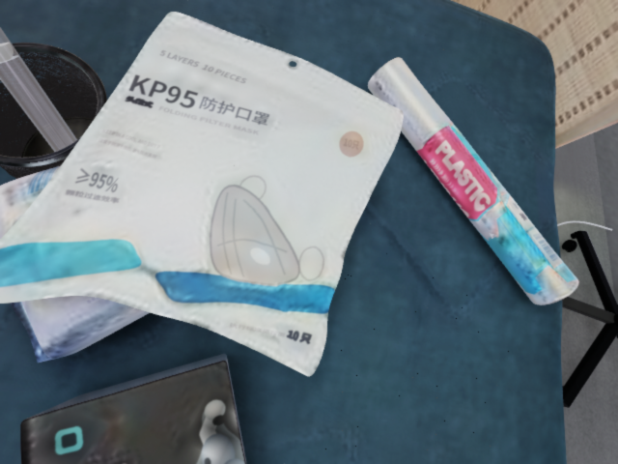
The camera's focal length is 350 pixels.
How far off is the point at [560, 108] from the plastic wrap roll at [422, 120]? Use m. Leave out the unit.
Answer:
0.342
Give the depth of the plastic wrap roll at [422, 120] relative to the camera. Use m. Leave out the unit.
Answer:
0.351
which of the point at [513, 176] and the point at [560, 108] does the camera see from farther away
Answer:
point at [560, 108]
Camera distance of the point at [492, 304]? Use m. Leave out the unit.
Answer:
0.357
How far back from the lens is the point at [408, 389]? Use m. Leave out the unit.
Answer:
0.313
Which sits in front relative to the camera, the point at [147, 73] or the point at [278, 45]?
Answer:
point at [147, 73]
Can you tell how far the point at [128, 15] is from the camera? Use m. Leave out the unit.
Answer:
0.351
